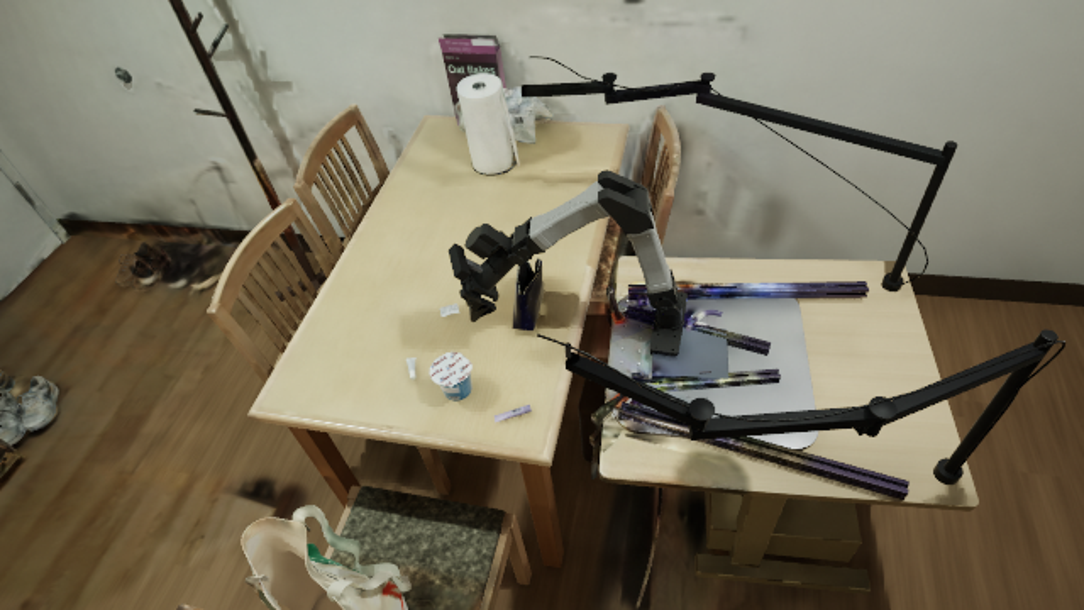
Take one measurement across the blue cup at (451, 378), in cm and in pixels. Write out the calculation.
Physical span: about 11.1 cm
Endpoints: (451, 352), (451, 399)
Apparent span = 399 - 352 = 47 px
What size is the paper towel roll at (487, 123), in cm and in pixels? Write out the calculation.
Physical span: about 30.6 cm
Endpoints: (477, 74), (498, 172)
Apparent span = sqrt((498 - 477)^2 + (172 - 74)^2) = 100 px
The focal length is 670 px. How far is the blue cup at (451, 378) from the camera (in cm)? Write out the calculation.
Depth = focal length * physical span / apparent span = 670 * 11.1 / 47 = 158.2 cm
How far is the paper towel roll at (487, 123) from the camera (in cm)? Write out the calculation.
Depth = focal length * physical span / apparent span = 670 * 30.6 / 100 = 205.0 cm
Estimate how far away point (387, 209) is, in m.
2.110
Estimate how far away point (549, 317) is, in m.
1.744
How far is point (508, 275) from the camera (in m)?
1.862
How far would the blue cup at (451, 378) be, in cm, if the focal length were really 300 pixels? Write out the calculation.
Depth = focal length * physical span / apparent span = 300 * 11.1 / 47 = 70.9 cm
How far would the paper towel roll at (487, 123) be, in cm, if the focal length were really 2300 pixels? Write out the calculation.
Depth = focal length * physical span / apparent span = 2300 * 30.6 / 100 = 703.8 cm
